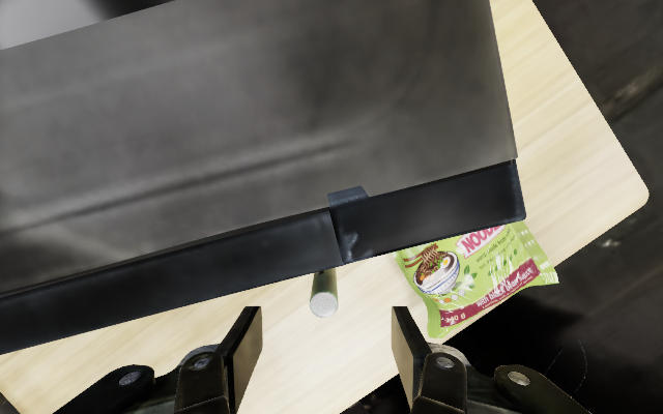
**Question:** Gripper needs to face the spot at x=260, y=368. What's the shift across and up/down? Round it.
**Answer:** Jog 10 cm left and 21 cm down.

**Question:** The spot at x=584, y=123 vs. the spot at x=348, y=319 — which is nearer the gripper?
**Answer:** It would be the spot at x=348, y=319.

**Question:** find the forward offset of the spot at x=260, y=368 from the fingertips along the approach axis
Round it.
**Answer:** Estimated 24 cm.

